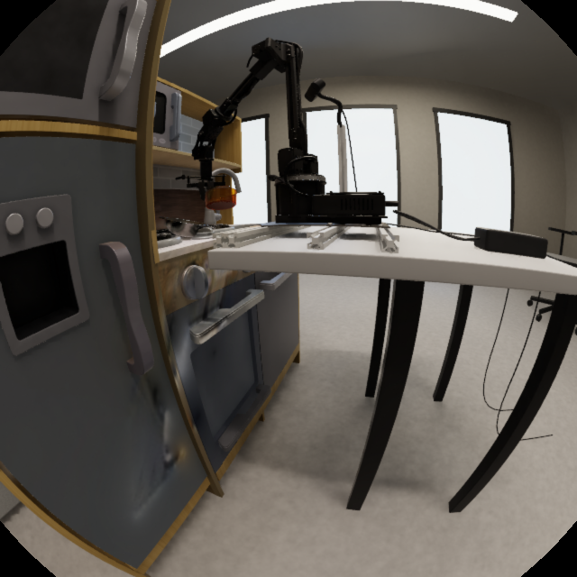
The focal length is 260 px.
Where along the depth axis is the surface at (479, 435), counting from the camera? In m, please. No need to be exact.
0.57

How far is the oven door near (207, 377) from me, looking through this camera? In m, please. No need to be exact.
0.47

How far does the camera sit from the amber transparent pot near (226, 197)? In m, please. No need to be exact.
0.58

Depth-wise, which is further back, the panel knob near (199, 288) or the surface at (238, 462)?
surface at (238, 462)

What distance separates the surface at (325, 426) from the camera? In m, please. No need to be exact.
0.74

